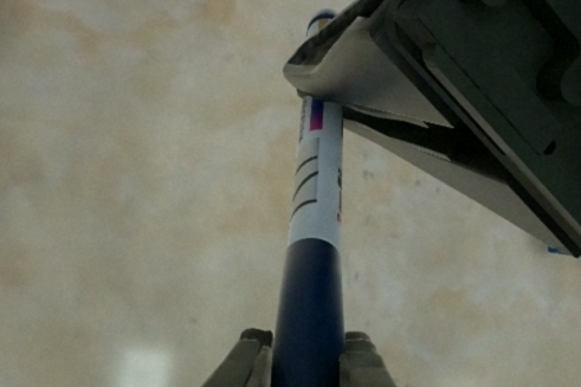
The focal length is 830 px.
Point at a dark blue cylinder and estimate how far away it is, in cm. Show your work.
Pixel: (310, 328)
Endpoints: (272, 352), (340, 354)
Apparent span = √((340 − 272)² + (354 − 352)²) = 68 px
Real span ≈ 1.1 cm
Distance from the camera = focal length × real span / apparent span = 830 × 1.1 / 68 = 13.4 cm
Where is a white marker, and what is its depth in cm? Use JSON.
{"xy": [312, 191], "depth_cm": 16.1}
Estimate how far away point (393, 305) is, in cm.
32.3
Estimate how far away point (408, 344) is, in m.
0.323
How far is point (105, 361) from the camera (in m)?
0.272
